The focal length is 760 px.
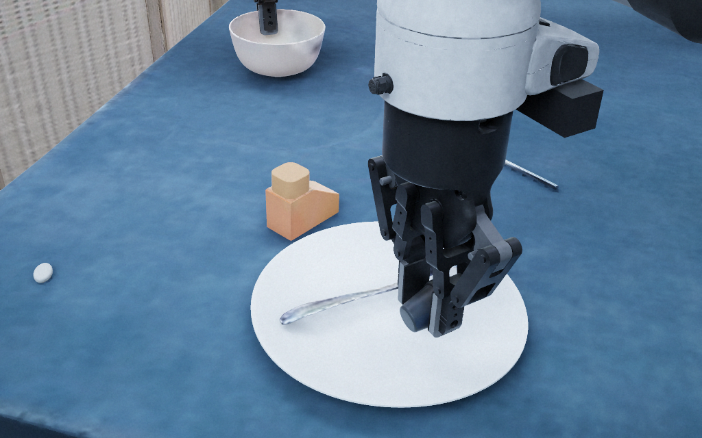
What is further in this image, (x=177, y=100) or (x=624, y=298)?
(x=177, y=100)

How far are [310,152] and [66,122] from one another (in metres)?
1.120

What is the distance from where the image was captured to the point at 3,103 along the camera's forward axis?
1.587m

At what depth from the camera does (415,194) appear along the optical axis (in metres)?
0.482

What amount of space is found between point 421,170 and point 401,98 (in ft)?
0.150

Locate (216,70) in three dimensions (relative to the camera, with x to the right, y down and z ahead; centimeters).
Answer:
(-16.5, -18.3, 94.1)

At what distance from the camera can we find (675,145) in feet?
2.709

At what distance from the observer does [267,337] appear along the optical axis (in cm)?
54.0

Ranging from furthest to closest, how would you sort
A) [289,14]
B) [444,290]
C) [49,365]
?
[289,14] → [49,365] → [444,290]

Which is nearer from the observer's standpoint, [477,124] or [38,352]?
[477,124]

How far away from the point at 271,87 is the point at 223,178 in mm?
207

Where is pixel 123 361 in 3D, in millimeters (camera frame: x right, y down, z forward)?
(-160, 100, 539)

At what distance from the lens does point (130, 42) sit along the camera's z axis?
1760 millimetres

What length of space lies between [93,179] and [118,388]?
0.275m

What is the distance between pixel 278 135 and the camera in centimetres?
81.3

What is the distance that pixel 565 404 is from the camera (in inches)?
20.49

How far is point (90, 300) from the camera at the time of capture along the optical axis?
23.18 inches

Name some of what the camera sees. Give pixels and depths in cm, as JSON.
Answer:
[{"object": "orange block", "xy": [297, 207], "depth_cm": 64.7}, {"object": "silver fork", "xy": [321, 304], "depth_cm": 56.7}, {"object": "bowl", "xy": [267, 53], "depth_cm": 88.0}]
